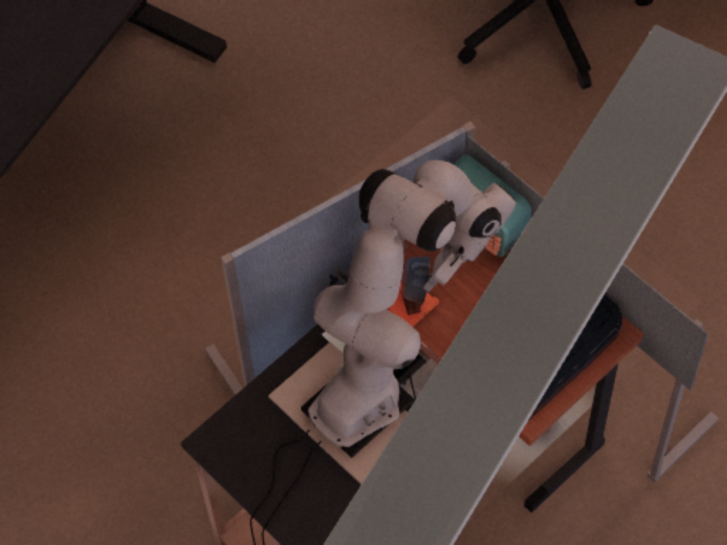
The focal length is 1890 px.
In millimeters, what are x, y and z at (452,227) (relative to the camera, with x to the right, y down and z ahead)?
(184, -93, 3904)

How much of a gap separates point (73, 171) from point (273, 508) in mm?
1685

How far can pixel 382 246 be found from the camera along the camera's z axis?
153.55 inches

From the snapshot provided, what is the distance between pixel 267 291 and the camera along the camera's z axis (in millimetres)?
4643

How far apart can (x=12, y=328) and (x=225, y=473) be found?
49.20 inches

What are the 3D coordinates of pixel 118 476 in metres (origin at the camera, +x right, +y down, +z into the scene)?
(-0.668, 0.556, 5.146)

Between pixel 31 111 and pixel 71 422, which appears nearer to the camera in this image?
pixel 31 111

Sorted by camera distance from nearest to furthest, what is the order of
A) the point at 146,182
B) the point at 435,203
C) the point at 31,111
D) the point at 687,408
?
the point at 435,203 → the point at 31,111 → the point at 687,408 → the point at 146,182

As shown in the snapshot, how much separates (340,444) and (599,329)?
67.7 centimetres

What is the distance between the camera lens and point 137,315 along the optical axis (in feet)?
17.665

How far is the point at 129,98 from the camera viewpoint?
5748mm

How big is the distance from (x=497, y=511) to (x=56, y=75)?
164.4 centimetres

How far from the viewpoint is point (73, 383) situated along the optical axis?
528.5 cm

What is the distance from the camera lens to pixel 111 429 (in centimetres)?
521.4

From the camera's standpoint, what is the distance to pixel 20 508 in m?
5.107

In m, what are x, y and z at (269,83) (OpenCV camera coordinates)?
(-0.288, -0.579, 5.763)

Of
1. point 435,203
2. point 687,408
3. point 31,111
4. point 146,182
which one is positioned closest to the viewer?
point 435,203

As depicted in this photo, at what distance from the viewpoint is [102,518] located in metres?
5.087

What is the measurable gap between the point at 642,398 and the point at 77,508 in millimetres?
1577

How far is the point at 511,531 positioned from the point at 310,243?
103.7 centimetres

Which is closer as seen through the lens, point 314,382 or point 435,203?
point 435,203

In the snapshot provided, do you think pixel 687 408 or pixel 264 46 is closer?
pixel 687 408

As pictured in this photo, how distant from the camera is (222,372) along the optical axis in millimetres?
5268
